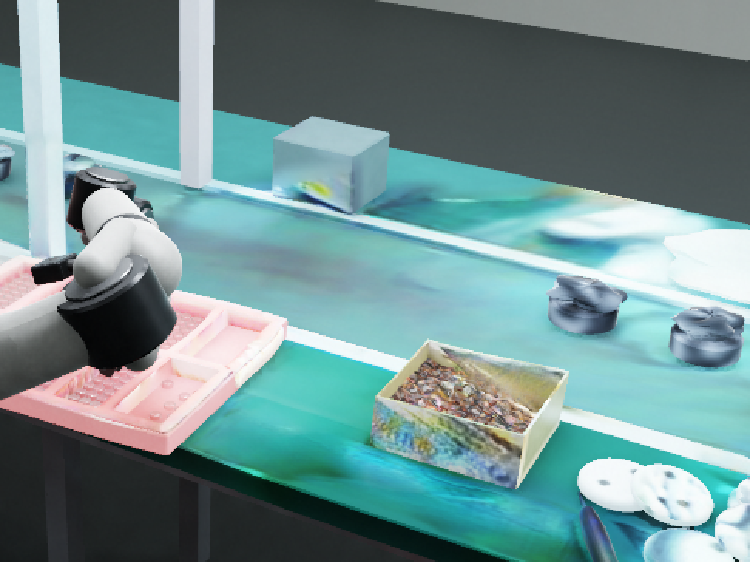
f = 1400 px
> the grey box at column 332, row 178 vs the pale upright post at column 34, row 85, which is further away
The grey box
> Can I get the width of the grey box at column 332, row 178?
About 0.19m
